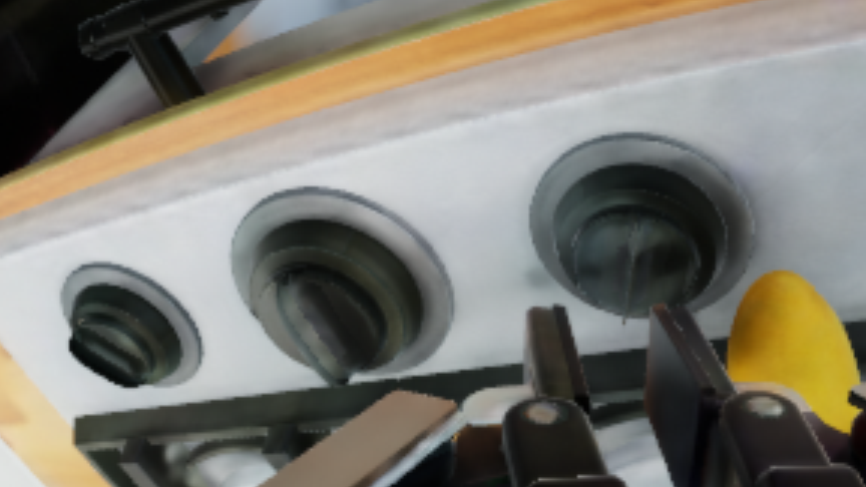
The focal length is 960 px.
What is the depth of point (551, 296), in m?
0.229
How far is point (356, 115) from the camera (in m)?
0.217
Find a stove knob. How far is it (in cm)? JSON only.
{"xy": [620, 217], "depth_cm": 19.1}
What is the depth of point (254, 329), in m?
0.264
